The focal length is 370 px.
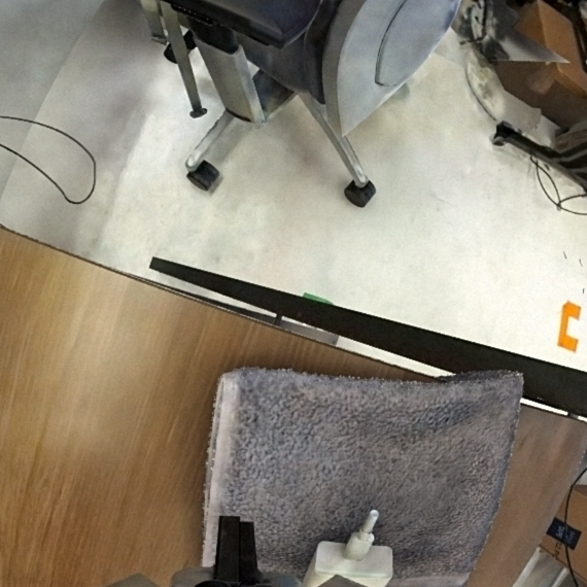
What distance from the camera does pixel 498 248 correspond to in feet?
3.237

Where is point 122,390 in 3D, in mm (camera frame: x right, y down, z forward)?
(-85, 50, 170)

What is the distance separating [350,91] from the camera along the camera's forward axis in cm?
41.3

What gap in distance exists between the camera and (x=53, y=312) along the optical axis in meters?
0.165

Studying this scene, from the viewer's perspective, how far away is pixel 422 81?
96.5 cm

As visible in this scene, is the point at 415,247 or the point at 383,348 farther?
the point at 415,247

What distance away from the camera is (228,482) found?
0.152 meters

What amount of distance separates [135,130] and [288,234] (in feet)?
1.604

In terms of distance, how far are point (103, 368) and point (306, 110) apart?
918mm

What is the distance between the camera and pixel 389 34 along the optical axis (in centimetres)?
33.8

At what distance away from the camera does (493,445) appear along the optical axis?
0.178 m

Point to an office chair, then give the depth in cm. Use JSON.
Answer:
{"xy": [261, 6], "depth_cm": 24.4}

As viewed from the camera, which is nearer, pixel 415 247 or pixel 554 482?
pixel 554 482

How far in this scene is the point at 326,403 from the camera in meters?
0.165

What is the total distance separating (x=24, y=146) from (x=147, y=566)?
3.564ft

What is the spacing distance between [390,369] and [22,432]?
20.7 centimetres

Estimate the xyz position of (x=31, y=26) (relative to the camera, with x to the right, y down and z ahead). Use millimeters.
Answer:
(-841, -903, 790)

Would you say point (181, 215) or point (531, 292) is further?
point (531, 292)
